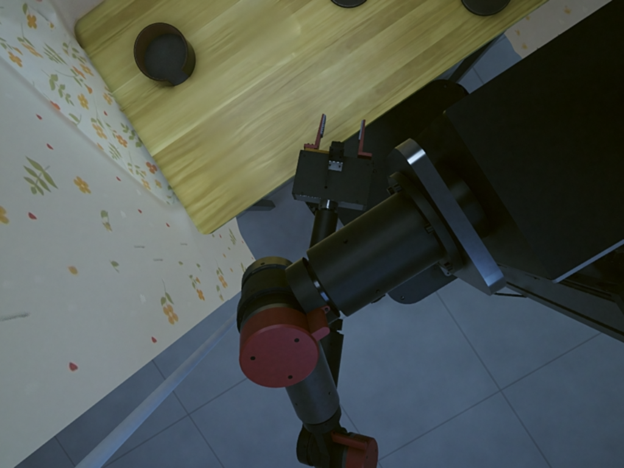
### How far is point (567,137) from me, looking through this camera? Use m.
~0.289 meters

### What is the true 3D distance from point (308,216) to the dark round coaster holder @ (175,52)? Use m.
~0.866 meters

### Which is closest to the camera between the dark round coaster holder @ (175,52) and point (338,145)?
point (338,145)

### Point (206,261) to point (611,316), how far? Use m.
~0.750 meters

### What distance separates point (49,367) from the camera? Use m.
~0.382 meters

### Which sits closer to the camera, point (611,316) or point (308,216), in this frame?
point (611,316)

